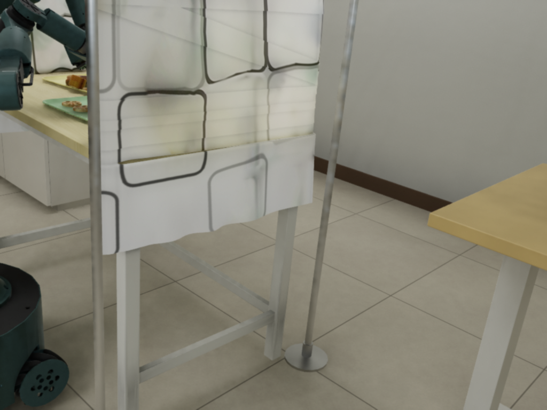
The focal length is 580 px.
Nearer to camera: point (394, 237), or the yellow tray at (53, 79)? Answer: Looking at point (394, 237) and the yellow tray at (53, 79), the camera sits closer to the yellow tray at (53, 79).
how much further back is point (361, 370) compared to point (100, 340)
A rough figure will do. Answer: Behind point (100, 340), at a greater camera distance, sits point (361, 370), by 0.6m.
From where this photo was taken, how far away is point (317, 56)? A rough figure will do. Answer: In this image, the depth of point (317, 56) is roughly 1.5m.
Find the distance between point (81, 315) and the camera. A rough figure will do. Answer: The image puts point (81, 315) at a depth of 2.0m.
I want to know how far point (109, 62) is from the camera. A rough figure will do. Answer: Point (109, 62) appears at a camera distance of 1.1m.
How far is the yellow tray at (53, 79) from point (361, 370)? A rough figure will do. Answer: Point (361, 370) lies at a distance from the yellow tray at (53, 79) of about 1.4m.
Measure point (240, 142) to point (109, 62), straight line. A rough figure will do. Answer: Point (109, 62) lies at a distance from point (240, 142) of about 0.4m.
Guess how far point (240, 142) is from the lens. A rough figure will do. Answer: The image puts point (240, 142) at a depth of 1.4m.
